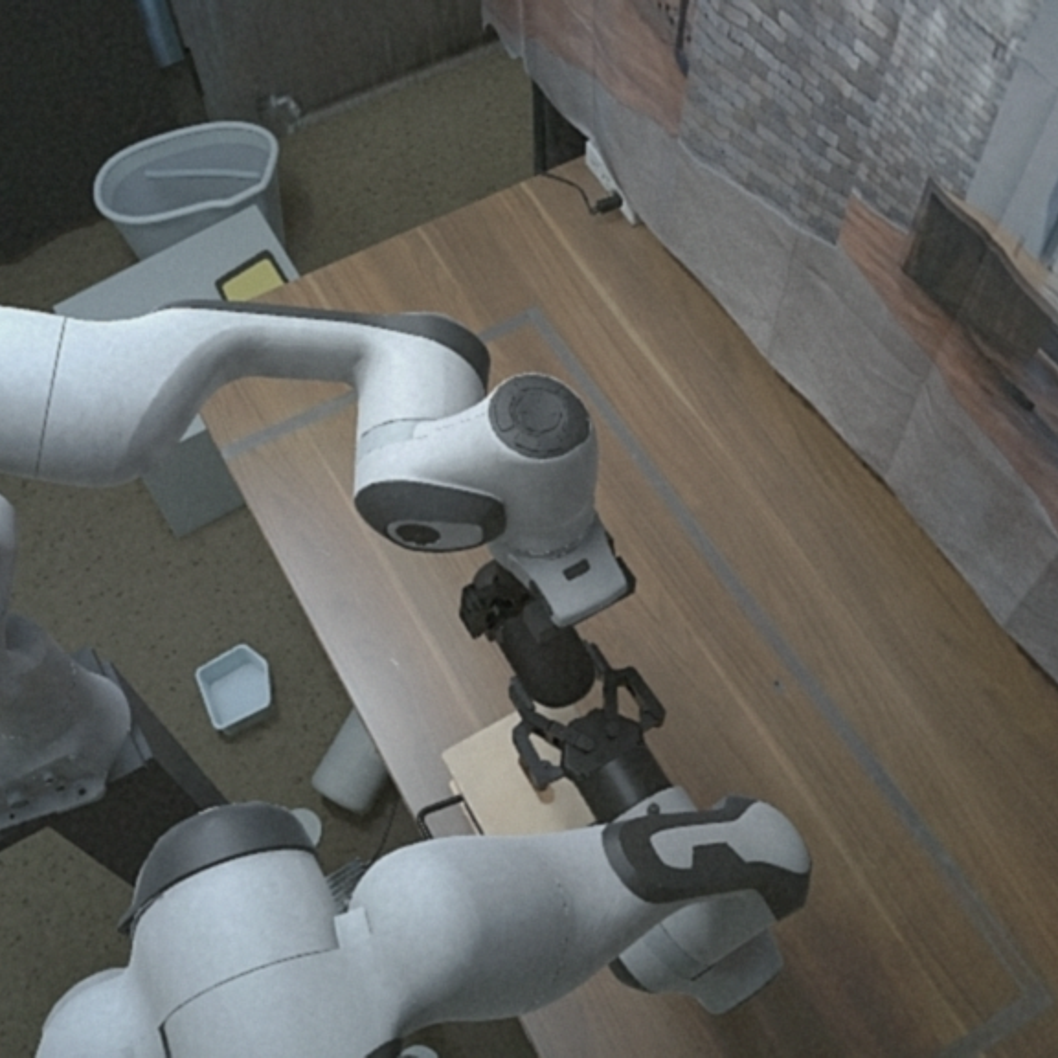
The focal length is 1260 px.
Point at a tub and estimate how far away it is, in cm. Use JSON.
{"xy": [236, 671], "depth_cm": 241.9}
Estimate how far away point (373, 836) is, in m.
2.269
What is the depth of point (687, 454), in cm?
162.2
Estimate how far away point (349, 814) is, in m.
2.289
